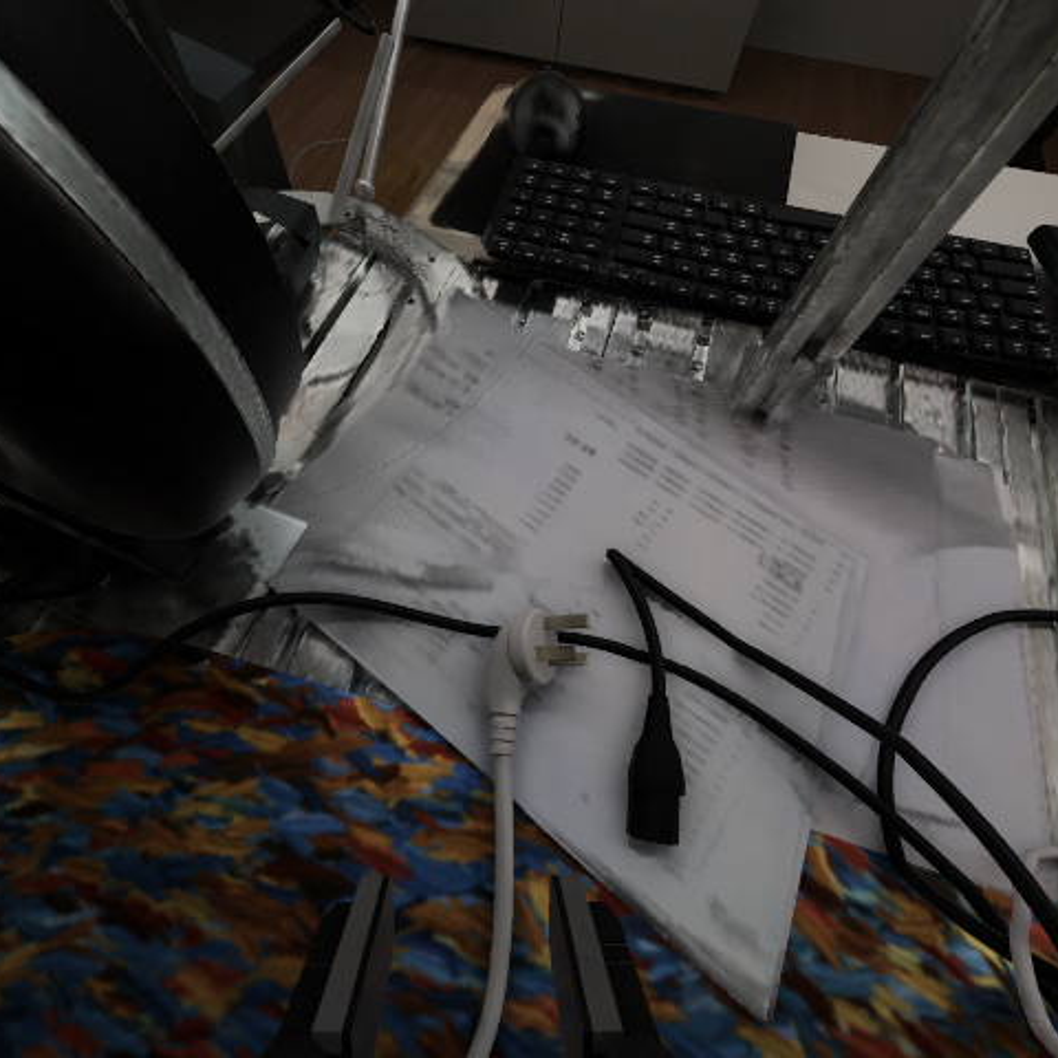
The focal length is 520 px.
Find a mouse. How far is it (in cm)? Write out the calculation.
Location: (556, 109)
Edges: (509, 115), (588, 115)
Size in the image = 588 - 509 = 79 px
Physical size ≈ 6.6 cm
Depth = focal length · physical size / size in the image = 520 · 6.6 / 79 = 43.4 cm
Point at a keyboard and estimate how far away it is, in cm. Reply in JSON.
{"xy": [677, 243], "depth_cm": 36.7}
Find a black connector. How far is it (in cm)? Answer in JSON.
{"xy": [657, 761], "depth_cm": 21.3}
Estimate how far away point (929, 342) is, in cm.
33.3
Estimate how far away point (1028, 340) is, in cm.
33.9
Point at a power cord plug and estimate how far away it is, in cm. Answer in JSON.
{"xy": [514, 649], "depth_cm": 21.7}
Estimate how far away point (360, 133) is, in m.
0.328
